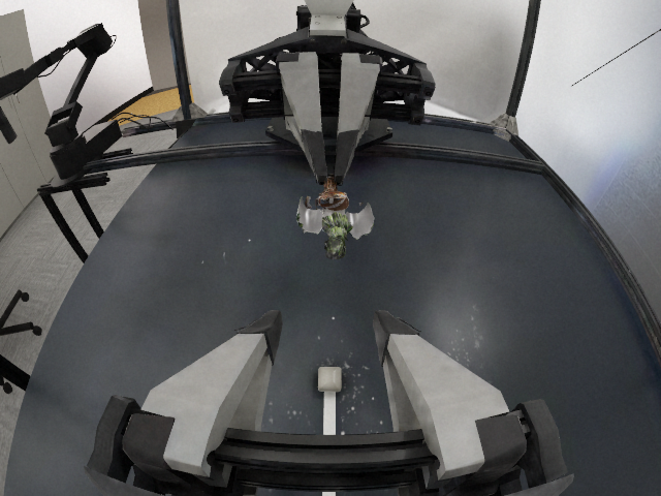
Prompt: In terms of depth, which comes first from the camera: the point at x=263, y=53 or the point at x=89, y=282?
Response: the point at x=263, y=53

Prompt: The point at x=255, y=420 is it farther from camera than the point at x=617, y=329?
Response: no

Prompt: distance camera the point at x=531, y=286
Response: roughly 10.5 inches

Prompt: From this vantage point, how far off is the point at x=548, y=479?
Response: roughly 1.9 inches

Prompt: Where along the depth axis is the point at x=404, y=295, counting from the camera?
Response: roughly 10.4 inches

